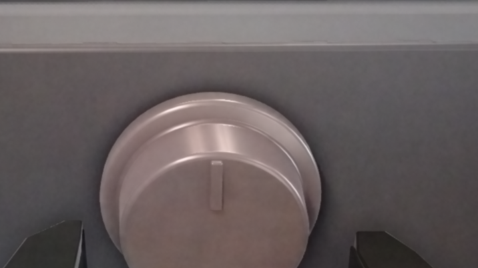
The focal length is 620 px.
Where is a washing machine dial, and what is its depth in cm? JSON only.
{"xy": [240, 165], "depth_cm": 12.0}
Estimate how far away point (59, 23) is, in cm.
13.1
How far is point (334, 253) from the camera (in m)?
0.150
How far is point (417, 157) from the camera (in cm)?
14.1
